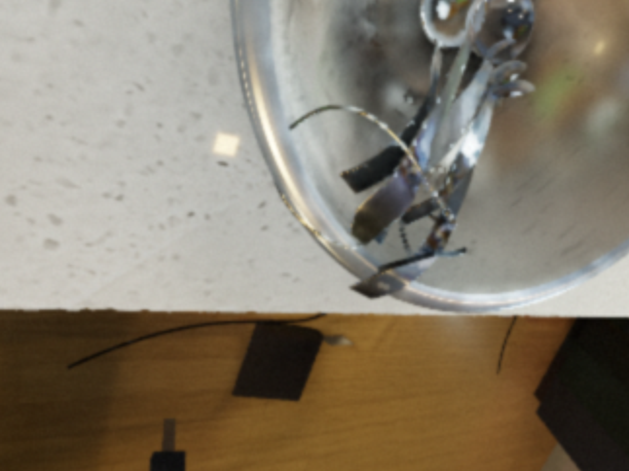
### Which of the measuring spoons at <462, 2> and the spot at pixel <203, 197> is the camera farther from?
The spot at pixel <203, 197>.

### The spot at pixel <20, 361> is how far from the camera? [cm]
132.6 cm.

### Give an estimate of the distance between the measuring spoons at <462, 2> and the spot at pixel <384, 246>. [cm]
10.3 cm.

### From the spot at pixel <517, 290>, how far is the spot at pixel <429, 331>? [cm]
166.9 cm.

### Camera distance of the spot at pixel <0, 36>? [cm]
13.6 cm.

